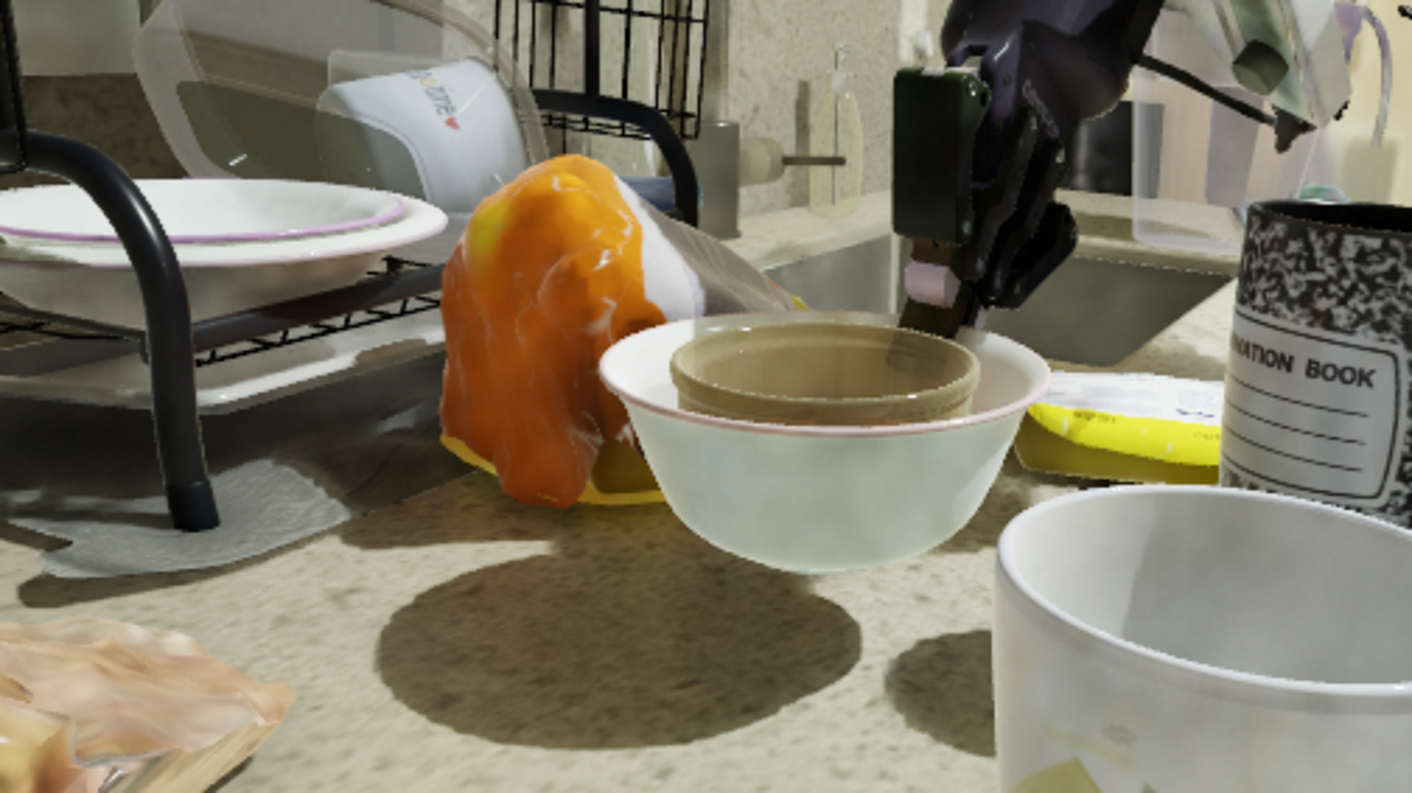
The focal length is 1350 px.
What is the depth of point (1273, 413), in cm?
40.8
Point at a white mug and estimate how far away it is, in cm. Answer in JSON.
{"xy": [1186, 774], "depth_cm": 24.5}
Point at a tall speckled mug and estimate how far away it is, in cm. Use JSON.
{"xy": [1365, 362], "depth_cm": 38.6}
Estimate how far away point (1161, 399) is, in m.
0.681
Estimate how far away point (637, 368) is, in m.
0.458
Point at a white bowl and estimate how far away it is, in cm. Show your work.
Location: (811, 483)
Opposite edges: (641, 442), (1010, 442)
Span in pixels = 1010 - 641 = 369 px
Physical span: about 11.4 cm
Distance = focal length * physical span / span in pixels = 1350 * 11.4 / 369 = 41.7 cm
